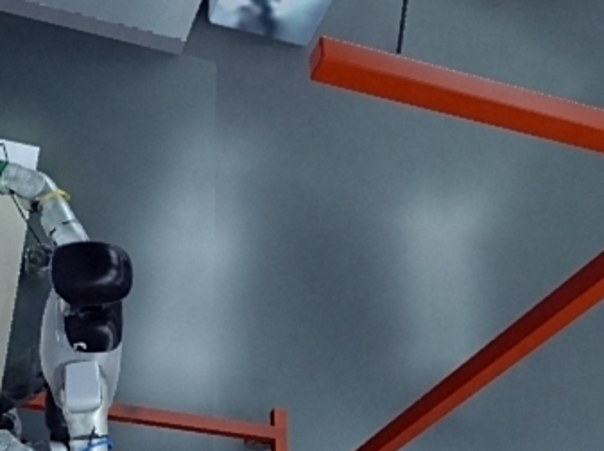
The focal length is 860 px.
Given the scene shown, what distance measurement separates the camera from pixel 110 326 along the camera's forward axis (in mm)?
1494

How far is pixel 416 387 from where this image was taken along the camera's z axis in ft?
10.092

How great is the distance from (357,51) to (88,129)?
2294mm

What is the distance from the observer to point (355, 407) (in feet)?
9.595

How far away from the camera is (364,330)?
313.1cm

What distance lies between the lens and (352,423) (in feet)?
9.455

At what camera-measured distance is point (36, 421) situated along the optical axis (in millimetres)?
2439

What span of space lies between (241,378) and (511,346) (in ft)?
4.490

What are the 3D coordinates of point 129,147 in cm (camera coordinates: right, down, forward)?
(-65.2, -29.4, 318.4)

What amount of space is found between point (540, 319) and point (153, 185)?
1.879 meters

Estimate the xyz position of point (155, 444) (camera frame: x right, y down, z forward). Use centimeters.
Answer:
(-44.8, 66.8, 255.1)

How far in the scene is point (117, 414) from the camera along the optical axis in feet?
7.949

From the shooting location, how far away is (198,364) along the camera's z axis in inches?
109.10

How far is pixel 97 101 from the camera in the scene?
3254mm

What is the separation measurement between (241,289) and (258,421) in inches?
19.53

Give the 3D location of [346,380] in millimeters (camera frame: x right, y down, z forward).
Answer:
(148, 535, 2973)
